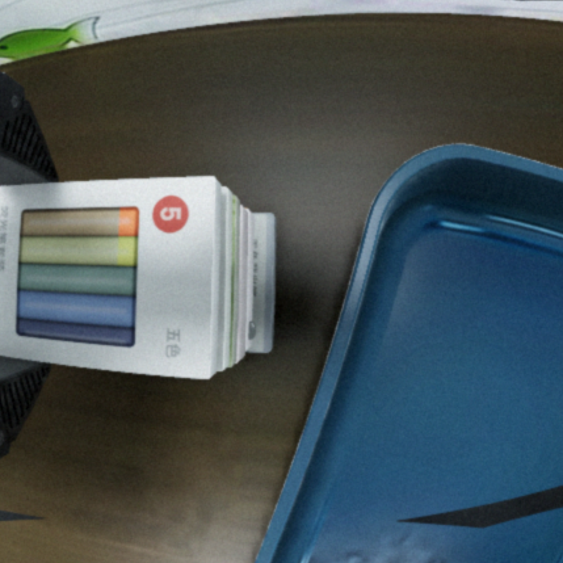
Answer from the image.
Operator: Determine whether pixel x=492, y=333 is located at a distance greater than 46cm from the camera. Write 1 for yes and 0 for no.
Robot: 0
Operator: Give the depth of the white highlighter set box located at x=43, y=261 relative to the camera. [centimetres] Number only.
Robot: 17.0
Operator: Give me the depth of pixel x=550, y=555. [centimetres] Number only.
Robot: 25.8
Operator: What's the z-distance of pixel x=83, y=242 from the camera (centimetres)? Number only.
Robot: 16.9
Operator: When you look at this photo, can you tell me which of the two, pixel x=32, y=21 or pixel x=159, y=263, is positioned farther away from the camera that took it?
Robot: pixel x=32, y=21
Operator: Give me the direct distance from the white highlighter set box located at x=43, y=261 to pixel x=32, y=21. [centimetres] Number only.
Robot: 19.7
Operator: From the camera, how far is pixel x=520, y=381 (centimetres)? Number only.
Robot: 26.3
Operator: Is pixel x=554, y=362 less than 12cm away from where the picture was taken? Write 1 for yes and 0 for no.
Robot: 0
